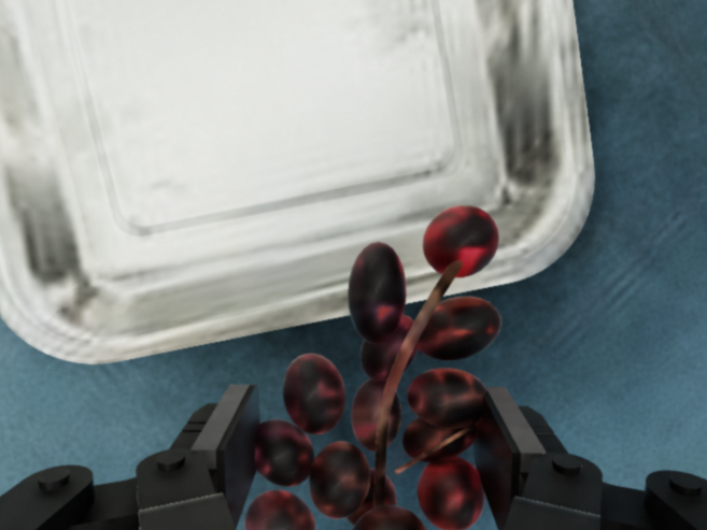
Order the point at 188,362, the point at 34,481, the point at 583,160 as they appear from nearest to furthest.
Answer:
the point at 34,481 < the point at 583,160 < the point at 188,362

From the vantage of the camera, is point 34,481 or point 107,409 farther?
point 107,409

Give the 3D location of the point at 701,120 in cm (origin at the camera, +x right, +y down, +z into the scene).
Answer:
(12.2, -5.1, 20.4)

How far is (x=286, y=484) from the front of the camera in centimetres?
14.7

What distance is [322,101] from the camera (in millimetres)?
193

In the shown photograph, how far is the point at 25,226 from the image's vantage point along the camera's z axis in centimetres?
18.2

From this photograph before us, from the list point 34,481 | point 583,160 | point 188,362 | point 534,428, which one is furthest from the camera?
point 188,362

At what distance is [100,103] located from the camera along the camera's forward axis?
189 mm

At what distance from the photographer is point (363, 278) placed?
13.7 cm

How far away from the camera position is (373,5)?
0.189m

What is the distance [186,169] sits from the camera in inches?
7.61

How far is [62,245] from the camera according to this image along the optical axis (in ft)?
0.630

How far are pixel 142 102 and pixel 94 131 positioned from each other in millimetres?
19

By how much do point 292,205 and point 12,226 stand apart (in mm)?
86

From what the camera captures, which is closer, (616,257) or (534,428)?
(534,428)

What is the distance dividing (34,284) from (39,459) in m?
0.068

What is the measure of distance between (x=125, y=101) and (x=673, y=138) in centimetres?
18.7

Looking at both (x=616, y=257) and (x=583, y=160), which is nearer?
(x=583, y=160)

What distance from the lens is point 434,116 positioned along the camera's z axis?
19.6 cm

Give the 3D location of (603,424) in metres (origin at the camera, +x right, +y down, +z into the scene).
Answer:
(0.093, 0.059, 0.219)

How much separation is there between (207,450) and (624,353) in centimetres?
16.3

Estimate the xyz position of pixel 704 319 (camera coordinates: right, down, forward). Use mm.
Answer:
(129, 20, 215)

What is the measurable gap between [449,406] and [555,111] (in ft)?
0.332
